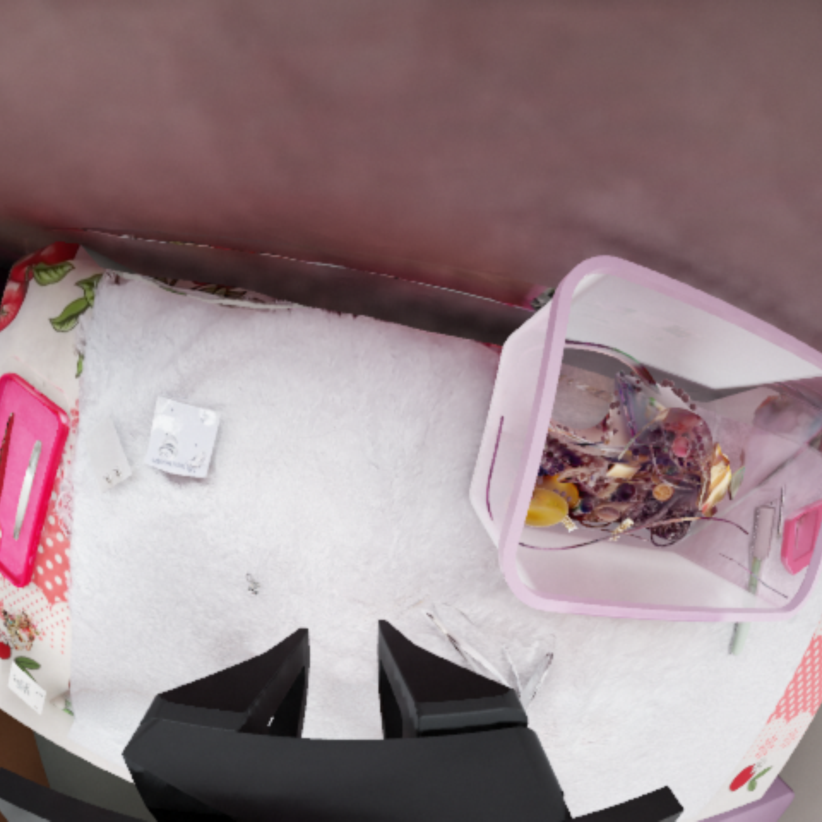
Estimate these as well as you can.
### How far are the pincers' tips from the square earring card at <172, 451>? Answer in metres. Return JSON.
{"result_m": 0.147}

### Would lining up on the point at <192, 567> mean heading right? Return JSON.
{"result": false}

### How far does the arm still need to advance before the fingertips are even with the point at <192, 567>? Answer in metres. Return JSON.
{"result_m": 0.107}

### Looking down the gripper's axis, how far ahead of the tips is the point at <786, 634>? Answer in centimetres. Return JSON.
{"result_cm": 6.5}

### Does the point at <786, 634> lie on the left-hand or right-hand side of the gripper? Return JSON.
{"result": "right"}

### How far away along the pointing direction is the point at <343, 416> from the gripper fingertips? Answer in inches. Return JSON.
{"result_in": 4.3}

